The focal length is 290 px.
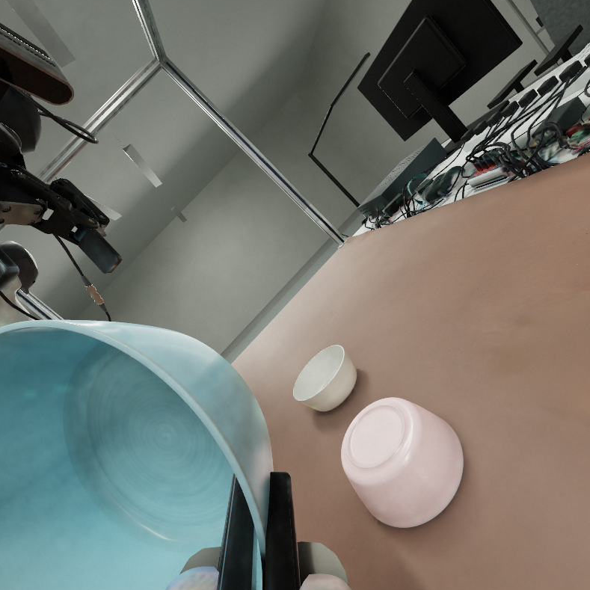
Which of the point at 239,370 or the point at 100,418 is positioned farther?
the point at 239,370

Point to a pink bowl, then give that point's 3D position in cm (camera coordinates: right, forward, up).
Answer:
[413,472], at (9.8, 25.2, -15.1)

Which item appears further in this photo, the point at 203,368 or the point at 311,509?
the point at 311,509

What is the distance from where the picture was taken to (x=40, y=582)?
9.9cm

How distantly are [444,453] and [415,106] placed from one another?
1345 millimetres

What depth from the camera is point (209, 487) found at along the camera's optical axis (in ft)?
0.390

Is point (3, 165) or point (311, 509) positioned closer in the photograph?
point (3, 165)

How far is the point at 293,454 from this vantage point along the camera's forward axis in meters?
0.462

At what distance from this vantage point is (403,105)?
1.249m

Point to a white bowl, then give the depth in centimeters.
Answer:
(324,378), 55.4 centimeters

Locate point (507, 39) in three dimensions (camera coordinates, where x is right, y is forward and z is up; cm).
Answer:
(58.7, 88.6, 71.6)

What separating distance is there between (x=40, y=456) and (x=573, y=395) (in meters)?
0.355

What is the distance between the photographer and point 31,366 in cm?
10.1

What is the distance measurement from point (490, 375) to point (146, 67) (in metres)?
1.624

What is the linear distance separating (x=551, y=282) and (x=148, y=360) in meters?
0.429

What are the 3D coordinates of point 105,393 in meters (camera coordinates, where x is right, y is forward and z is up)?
(-0.087, 0.124, -0.045)

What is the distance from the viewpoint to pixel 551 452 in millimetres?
230

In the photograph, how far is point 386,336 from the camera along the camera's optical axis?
52.2 centimetres

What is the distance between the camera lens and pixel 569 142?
21.11 inches
